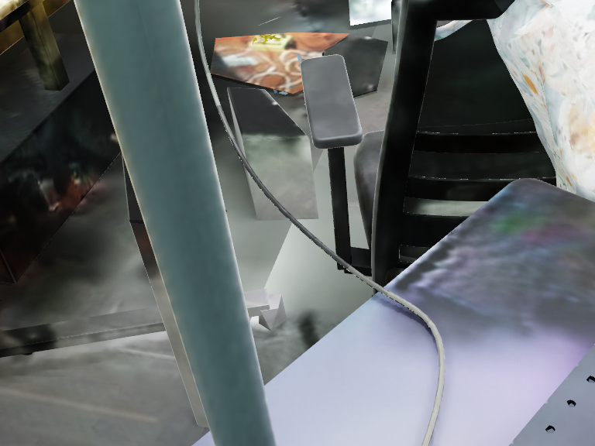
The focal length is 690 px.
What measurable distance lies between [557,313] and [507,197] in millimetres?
143

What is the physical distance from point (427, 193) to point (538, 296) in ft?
1.457

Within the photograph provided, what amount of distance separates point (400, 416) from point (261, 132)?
1590 mm

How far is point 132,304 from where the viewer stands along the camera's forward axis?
1922 mm

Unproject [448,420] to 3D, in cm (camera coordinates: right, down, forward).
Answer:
(9.9, 12.9, 44.7)

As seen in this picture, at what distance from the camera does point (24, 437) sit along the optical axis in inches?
63.54

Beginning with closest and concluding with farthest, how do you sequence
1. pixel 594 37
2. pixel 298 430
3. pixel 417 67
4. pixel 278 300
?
1. pixel 298 430
2. pixel 594 37
3. pixel 417 67
4. pixel 278 300

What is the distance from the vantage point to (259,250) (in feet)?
6.706

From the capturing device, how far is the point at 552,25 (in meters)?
0.623

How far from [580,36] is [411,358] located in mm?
331

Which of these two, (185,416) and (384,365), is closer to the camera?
(384,365)

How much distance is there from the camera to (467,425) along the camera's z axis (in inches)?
17.46

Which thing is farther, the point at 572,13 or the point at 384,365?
the point at 572,13

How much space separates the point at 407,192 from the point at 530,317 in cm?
47.5

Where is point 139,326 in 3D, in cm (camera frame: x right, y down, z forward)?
(-38.9, 25.4, 168.6)

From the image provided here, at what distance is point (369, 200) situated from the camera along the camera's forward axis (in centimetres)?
118.6

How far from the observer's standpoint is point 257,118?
2050mm

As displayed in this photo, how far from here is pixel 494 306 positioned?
52.0 centimetres

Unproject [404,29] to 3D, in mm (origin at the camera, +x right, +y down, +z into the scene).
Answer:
(115, -209, 738)

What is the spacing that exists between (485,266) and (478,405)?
0.444ft

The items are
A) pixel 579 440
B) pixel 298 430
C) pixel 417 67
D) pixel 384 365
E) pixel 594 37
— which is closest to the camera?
pixel 579 440

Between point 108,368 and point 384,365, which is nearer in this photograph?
point 384,365

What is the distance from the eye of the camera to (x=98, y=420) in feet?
5.344
